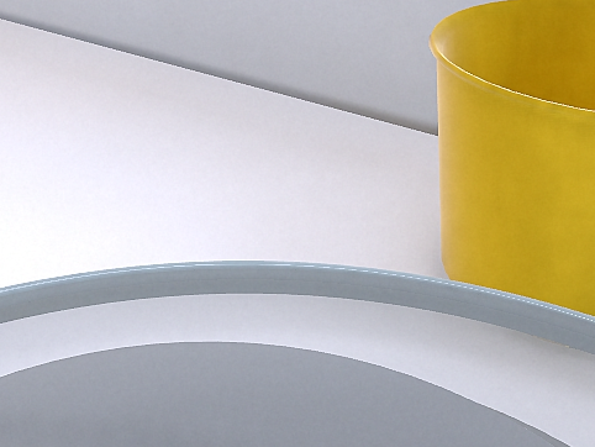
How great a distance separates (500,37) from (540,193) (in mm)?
108

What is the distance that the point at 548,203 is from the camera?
279 millimetres

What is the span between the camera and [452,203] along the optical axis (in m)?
0.320

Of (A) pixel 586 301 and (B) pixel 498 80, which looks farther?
(B) pixel 498 80

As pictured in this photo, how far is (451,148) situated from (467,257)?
0.042 meters

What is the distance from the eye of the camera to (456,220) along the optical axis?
0.321 meters

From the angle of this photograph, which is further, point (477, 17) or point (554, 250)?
point (477, 17)

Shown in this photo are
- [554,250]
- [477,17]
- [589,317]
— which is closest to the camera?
[589,317]

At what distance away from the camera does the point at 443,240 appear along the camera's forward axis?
342mm

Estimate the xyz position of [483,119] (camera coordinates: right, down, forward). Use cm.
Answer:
(6.2, -3.5, 28.3)

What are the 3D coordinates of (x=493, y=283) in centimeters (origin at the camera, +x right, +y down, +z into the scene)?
(7.1, 2.2, 31.3)

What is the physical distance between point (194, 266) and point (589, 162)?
0.125m

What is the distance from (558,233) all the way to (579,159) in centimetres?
2.9

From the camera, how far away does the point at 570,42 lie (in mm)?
371

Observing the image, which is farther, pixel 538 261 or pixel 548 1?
pixel 548 1

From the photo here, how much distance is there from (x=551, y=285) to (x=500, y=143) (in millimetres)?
53

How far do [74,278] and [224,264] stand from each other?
4.1 cm

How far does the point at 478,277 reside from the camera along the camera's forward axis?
318 millimetres

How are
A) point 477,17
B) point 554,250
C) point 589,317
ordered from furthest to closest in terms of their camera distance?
point 477,17 > point 554,250 > point 589,317

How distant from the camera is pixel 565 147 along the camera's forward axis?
26.5 centimetres

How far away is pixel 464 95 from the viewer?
289 millimetres

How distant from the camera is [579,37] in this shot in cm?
37.1

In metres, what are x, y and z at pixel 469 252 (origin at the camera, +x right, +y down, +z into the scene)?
(0.064, 0.011, 0.318)
